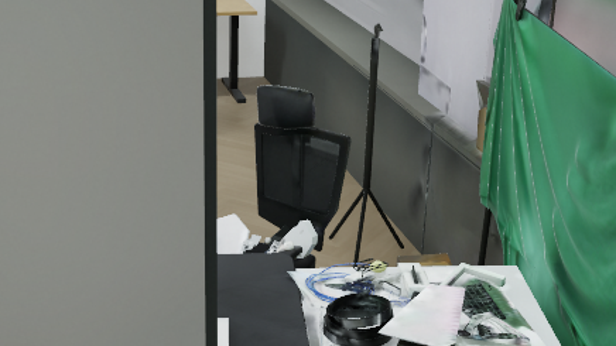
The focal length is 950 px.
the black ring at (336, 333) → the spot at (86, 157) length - 1.7 m
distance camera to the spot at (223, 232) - 3.8 m
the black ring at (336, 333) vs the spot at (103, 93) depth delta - 1.7 m
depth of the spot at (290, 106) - 3.9 m
